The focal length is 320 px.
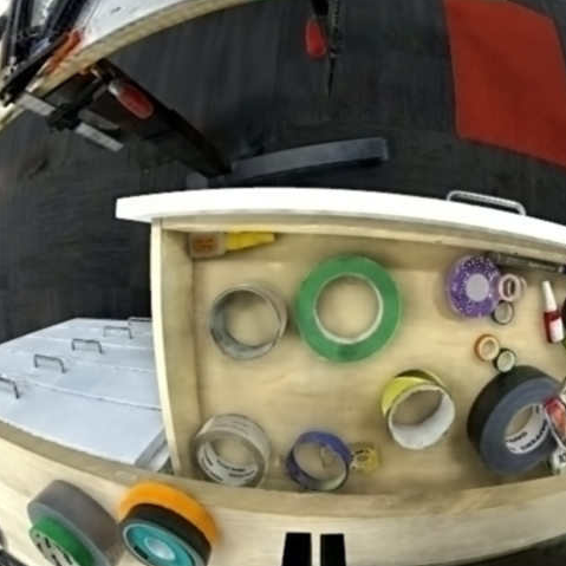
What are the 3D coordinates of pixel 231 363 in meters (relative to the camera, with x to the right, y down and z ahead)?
(-0.067, 0.101, 0.393)

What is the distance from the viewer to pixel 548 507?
0.199 metres

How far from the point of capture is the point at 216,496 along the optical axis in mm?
261

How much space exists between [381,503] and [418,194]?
101.1 centimetres

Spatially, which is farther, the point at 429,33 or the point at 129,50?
the point at 129,50

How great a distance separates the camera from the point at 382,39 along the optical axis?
0.977m

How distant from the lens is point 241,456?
0.404 m

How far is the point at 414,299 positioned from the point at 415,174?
0.832 meters

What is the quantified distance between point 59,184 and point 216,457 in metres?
1.450

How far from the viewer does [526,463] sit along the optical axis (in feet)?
0.977

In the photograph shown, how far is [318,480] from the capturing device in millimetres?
379

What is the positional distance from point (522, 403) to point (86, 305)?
4.934 feet

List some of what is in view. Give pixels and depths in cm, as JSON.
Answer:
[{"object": "gray duct tape", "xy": [63, 496], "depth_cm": 25.0}, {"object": "drawer cabinet", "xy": [125, 423], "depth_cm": 39.0}, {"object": "black tape", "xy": [537, 441], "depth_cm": 29.9}, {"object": "large green tape roll", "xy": [391, 317], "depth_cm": 33.5}]

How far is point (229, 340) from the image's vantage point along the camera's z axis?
1.227 feet

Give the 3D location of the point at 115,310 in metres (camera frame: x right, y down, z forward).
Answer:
(-0.707, 0.092, 1.216)

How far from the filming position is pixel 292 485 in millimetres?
398

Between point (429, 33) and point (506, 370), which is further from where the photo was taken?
point (429, 33)

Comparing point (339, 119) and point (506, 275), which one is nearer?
point (506, 275)
